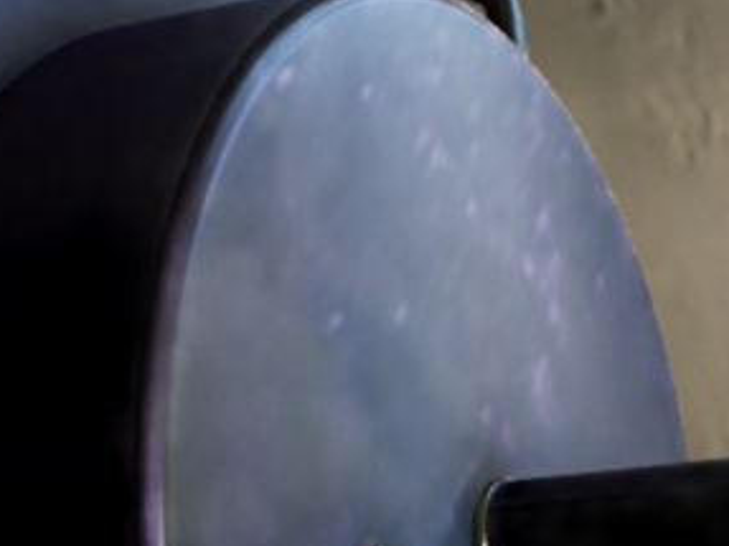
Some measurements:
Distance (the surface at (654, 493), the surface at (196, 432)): 5.1 cm
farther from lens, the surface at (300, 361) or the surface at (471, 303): the surface at (471, 303)
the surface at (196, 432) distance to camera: 14.8 cm
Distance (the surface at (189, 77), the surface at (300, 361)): 2.7 cm
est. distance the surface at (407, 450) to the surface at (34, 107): 4.8 cm
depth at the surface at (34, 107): 17.4 cm
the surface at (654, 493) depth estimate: 17.7 cm
